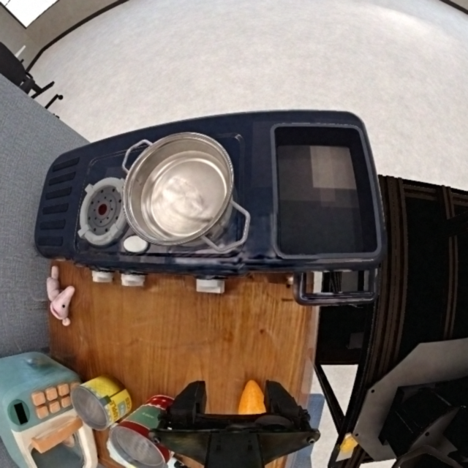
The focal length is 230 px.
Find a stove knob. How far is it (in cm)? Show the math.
Location: (200, 287)
Edge pixels: (196, 285), (224, 286)
Apparent size = sqrt((224 - 196)^2 + (286 - 285)^2) = 28 px
Actual size: about 2.7 cm
Distance = focal length * actual size / apparent size = 230 * 2.7 / 28 = 22.2 cm
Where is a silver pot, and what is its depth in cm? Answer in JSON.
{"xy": [171, 176], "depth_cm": 21.4}
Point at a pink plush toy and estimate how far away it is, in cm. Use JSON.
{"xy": [62, 299], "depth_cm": 25.7}
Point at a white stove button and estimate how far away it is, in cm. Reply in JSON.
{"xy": [133, 244], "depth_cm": 21.8}
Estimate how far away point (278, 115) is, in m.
0.217
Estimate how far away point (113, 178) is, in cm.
23.6
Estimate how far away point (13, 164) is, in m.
0.227
